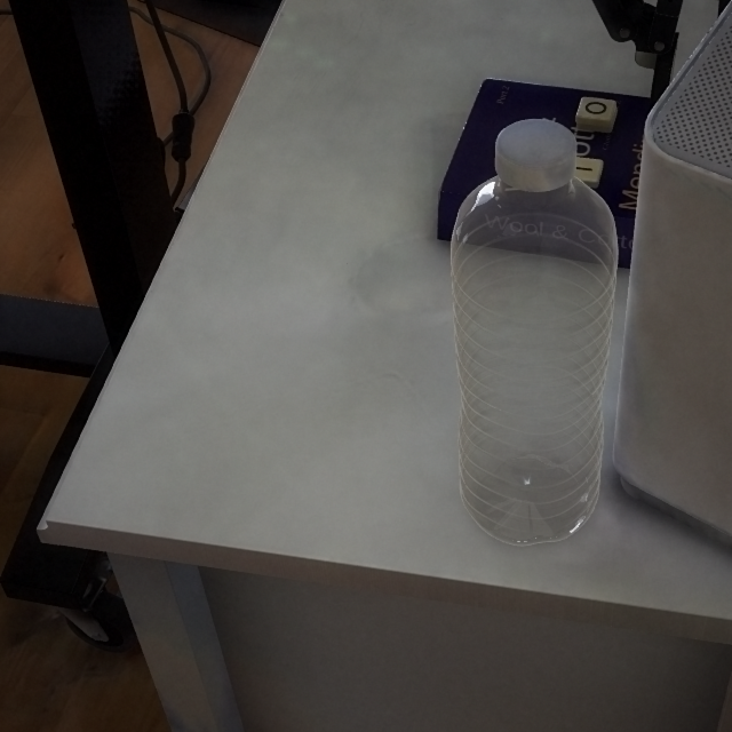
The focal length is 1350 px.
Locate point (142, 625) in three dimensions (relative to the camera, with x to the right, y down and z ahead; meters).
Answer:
(-0.115, 0.133, 0.693)

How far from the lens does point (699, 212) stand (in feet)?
1.523

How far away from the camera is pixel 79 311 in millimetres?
1428

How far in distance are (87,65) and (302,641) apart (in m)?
0.562

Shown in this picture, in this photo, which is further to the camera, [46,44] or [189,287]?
[46,44]

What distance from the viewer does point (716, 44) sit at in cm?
48.1

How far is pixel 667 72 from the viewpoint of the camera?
2.275 ft

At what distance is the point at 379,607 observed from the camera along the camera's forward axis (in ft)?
2.246

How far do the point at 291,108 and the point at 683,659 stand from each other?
39.2 cm

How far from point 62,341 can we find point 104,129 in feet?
1.090

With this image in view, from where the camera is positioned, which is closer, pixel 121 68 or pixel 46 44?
pixel 46 44

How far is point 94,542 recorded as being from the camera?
2.029 ft

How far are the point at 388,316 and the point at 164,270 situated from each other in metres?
0.127

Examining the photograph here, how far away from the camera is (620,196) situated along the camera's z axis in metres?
0.693

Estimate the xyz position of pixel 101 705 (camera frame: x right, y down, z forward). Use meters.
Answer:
(-0.245, 0.313, 1.245)

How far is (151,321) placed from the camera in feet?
2.285

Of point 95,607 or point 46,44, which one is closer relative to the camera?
point 46,44
